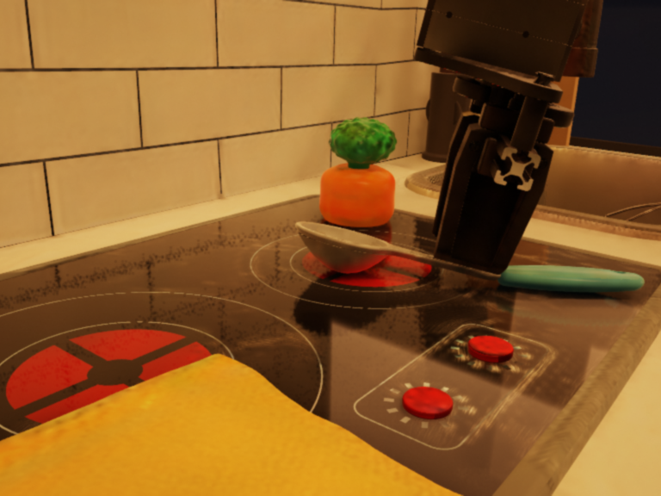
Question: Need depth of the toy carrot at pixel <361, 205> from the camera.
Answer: around 0.293m

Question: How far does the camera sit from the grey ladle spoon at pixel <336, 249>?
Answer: around 0.221m

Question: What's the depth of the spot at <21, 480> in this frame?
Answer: around 0.111m

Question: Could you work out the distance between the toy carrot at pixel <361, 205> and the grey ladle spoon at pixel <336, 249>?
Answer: around 0.076m

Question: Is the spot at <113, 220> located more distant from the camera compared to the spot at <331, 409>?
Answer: yes

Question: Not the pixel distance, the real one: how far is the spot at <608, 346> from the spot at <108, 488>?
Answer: around 0.145m

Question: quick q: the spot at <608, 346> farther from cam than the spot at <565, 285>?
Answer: no

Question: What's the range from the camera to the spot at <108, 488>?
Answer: around 0.109m

